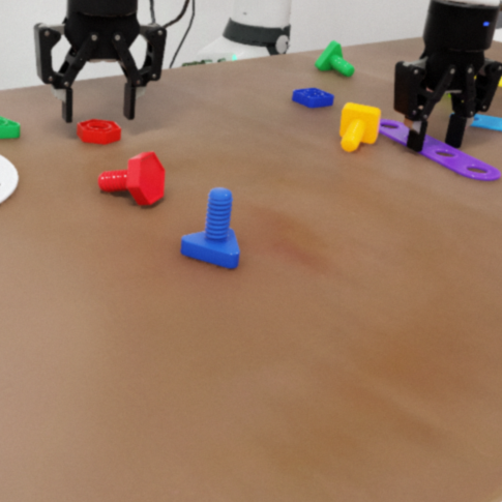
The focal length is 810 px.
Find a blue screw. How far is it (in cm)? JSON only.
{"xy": [211, 247], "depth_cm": 64.7}
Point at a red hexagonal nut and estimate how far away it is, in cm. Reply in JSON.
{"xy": [94, 127], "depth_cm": 91.8}
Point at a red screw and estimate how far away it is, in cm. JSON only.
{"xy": [150, 175], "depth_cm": 74.6}
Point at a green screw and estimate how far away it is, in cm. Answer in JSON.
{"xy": [325, 60], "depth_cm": 127.7}
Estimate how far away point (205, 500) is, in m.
0.414
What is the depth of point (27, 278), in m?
0.609
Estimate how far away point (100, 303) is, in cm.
58.4
